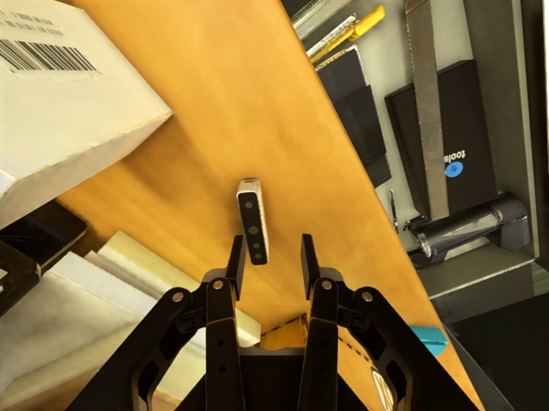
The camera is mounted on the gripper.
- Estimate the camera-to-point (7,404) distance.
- 8.5 inches
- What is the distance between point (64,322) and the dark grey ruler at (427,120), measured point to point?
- 17.9 inches
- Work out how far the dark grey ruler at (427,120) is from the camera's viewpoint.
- 11.5 inches
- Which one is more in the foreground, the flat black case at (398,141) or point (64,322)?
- point (64,322)
